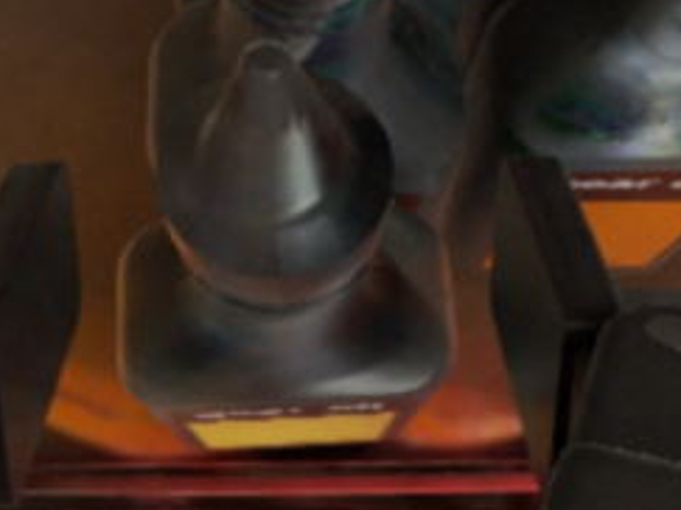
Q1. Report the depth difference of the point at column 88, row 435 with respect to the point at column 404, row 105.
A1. The point at column 88, row 435 sits 0.097 meters further back.

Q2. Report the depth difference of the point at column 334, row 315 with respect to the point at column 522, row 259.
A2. The point at column 334, row 315 sits 0.037 meters further back.

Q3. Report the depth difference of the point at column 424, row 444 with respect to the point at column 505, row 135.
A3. The point at column 424, row 444 sits 0.080 meters further back.

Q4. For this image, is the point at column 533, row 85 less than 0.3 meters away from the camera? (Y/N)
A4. Y.

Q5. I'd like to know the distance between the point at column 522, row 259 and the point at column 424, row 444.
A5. ~0.176 meters

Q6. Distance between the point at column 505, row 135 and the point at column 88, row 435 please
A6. They're about 0.138 meters apart.

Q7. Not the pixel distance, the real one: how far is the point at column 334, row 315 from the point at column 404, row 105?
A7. About 0.048 meters, straight-line.

